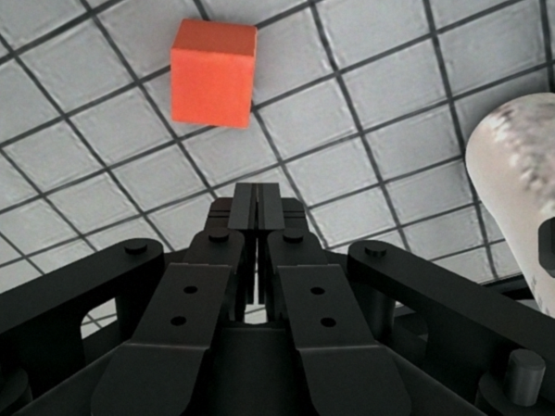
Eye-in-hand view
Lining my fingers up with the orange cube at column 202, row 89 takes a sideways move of 24 mm to the left.
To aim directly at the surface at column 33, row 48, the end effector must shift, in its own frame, up.
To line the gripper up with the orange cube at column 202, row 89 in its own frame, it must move 28 mm up.
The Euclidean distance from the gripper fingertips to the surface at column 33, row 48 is 160 mm.
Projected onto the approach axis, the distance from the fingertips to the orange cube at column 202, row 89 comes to 75 mm.
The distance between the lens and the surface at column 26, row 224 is 316 mm.
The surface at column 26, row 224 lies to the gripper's left.
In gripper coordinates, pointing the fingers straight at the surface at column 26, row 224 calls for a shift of 148 mm to the left and 70 mm down.
